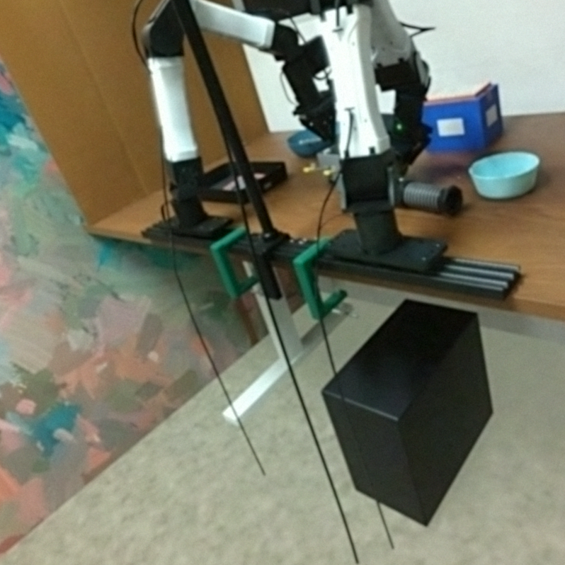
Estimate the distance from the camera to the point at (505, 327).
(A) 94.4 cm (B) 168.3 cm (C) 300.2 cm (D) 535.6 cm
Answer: B
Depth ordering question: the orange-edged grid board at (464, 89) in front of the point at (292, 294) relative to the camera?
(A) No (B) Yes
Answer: B
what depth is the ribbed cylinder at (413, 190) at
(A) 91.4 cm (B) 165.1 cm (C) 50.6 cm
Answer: A
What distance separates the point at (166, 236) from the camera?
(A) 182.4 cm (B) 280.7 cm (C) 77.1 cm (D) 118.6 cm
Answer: D
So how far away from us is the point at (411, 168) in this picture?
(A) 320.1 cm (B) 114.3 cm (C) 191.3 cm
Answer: B
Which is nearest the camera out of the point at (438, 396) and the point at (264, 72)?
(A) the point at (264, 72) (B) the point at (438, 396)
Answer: B
